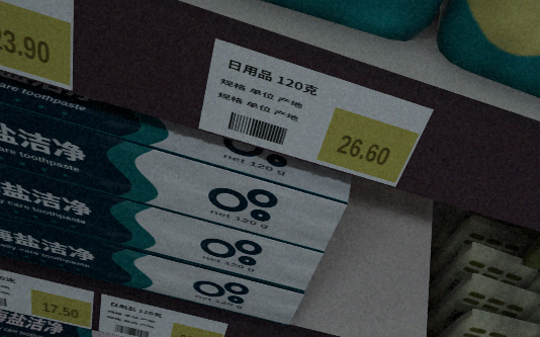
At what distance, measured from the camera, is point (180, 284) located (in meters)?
0.404

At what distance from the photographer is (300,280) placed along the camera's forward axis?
0.373m

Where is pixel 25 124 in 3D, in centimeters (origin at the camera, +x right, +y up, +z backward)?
(-11.4, 2.0, -31.2)

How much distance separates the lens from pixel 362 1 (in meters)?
0.233

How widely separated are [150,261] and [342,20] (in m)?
0.212

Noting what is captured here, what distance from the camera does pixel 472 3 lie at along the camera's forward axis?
0.224m

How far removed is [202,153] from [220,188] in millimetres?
21

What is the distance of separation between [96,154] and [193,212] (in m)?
0.057

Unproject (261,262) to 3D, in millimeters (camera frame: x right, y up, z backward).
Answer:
(-5, -57, -366)

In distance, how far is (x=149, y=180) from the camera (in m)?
0.326

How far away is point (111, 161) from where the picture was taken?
1.049 ft

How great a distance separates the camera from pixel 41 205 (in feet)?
1.198

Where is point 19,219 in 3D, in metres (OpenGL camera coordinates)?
(-0.144, -0.031, -0.381)

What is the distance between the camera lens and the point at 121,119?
12.33 inches

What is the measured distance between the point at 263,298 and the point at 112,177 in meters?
0.129

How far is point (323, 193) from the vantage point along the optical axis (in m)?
0.308
